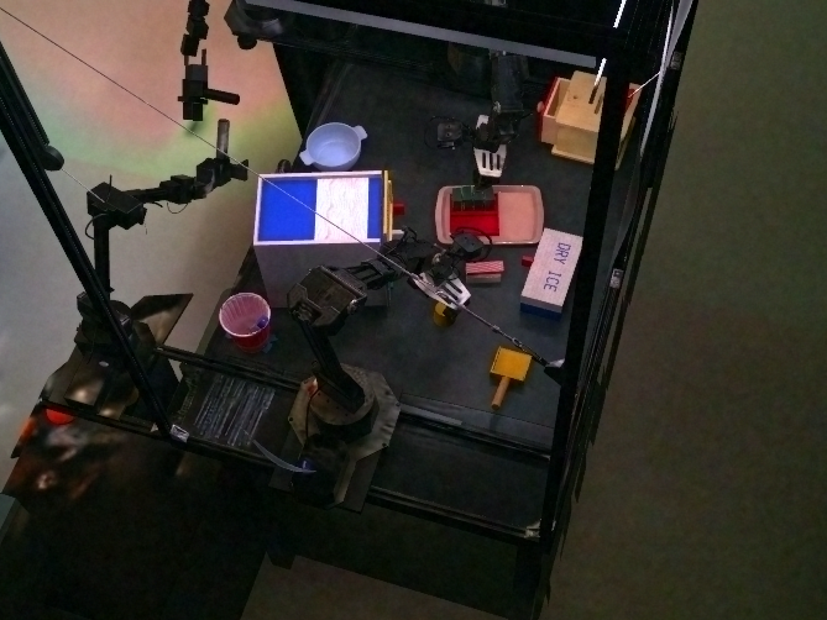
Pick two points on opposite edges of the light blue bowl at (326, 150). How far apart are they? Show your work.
Actual size ~ 12.4 cm
Edges: (309, 135), (359, 156)
Size in pixels = sqrt((359 - 309)**2 + (156 - 135)**2) = 54 px
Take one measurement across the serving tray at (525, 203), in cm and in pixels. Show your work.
Actual size ~ 9.3 cm
Edges: (499, 214), (543, 214)
Size in pixels = 543 - 499 = 44 px
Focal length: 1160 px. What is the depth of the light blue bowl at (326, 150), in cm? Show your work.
Depth = focal length * actual size / size in pixels = 1160 * 12.4 / 54 = 266.4 cm
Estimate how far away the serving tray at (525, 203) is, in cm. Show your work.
Depth = focal length * actual size / size in pixels = 1160 * 9.3 / 44 = 245.2 cm
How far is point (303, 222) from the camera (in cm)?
221.2
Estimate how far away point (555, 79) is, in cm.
250.7
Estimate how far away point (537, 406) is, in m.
2.246
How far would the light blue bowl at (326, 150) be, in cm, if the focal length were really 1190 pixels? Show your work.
Depth = focal length * actual size / size in pixels = 1190 * 12.4 / 54 = 273.3 cm
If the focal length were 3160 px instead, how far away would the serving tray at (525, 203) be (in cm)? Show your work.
Depth = focal length * actual size / size in pixels = 3160 * 9.3 / 44 = 667.9 cm
